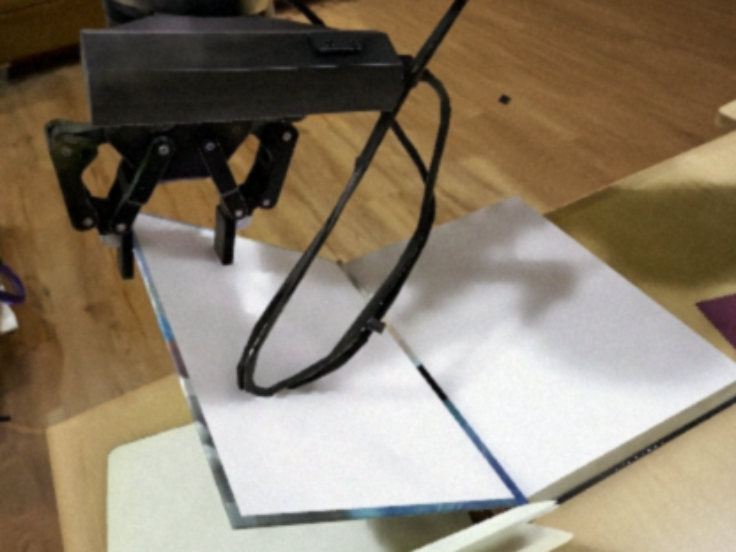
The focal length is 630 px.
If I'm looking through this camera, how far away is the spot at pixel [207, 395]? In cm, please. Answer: Approximately 29.9 cm.
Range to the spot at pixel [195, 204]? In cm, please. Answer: Looks like 196.2 cm.
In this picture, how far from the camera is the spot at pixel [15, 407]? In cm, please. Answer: Depth: 142.1 cm.
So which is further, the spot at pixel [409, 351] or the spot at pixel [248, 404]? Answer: The spot at pixel [409, 351].
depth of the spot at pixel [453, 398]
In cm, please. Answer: 43.2 cm from the camera.
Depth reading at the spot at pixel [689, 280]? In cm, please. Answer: 53.8 cm.
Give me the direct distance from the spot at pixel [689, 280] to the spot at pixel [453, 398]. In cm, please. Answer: Straight line: 24.5 cm.
